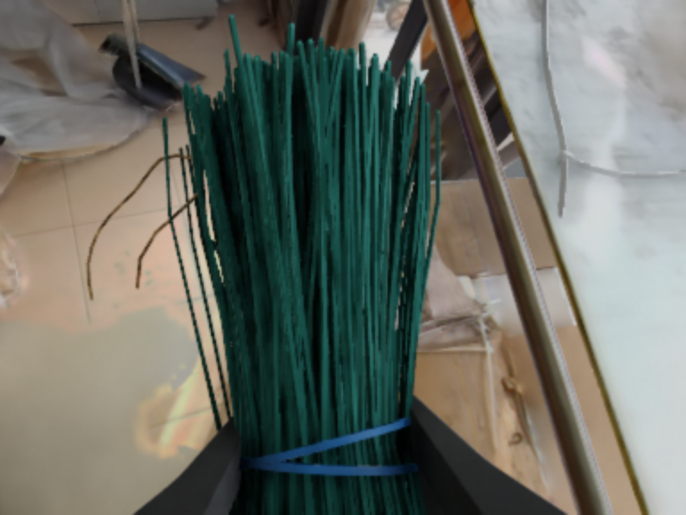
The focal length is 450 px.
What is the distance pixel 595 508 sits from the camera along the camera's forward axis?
0.456 feet

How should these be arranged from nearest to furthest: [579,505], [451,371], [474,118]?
1. [579,505]
2. [474,118]
3. [451,371]

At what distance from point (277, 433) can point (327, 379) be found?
1.4cm

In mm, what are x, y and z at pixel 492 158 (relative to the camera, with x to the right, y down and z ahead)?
(58, -39, 181)

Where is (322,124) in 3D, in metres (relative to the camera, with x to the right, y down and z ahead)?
(-0.004, -0.028, 0.095)

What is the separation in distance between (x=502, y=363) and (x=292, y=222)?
15.34 inches

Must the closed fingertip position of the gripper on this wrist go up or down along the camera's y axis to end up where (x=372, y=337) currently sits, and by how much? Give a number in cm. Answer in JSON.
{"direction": "up", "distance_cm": 2.3}

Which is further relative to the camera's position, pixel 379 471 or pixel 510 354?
pixel 510 354

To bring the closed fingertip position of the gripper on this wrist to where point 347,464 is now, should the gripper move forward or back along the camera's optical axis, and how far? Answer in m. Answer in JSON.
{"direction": "back", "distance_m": 0.027}

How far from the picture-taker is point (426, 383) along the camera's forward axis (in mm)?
407

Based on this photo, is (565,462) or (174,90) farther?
(174,90)

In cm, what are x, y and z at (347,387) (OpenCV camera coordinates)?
(0.1, 2.5, 8.7)

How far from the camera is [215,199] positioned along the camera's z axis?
10.2 cm

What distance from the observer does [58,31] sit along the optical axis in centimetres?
133.8

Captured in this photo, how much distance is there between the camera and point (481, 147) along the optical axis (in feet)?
0.600

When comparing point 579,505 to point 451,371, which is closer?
point 579,505

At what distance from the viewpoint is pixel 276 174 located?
0.097 meters

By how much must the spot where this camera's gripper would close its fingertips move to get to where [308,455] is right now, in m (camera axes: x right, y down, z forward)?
(-0.003, -0.004, -0.027)

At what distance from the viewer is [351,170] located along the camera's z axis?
0.098 m

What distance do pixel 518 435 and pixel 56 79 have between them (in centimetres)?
151.9

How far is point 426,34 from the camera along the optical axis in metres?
0.536

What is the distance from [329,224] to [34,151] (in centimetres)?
140.3

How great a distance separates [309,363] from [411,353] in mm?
24

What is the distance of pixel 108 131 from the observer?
1.360 meters

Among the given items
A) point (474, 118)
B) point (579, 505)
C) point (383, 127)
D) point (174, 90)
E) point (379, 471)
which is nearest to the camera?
point (379, 471)

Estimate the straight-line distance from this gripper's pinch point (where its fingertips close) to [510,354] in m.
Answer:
0.368
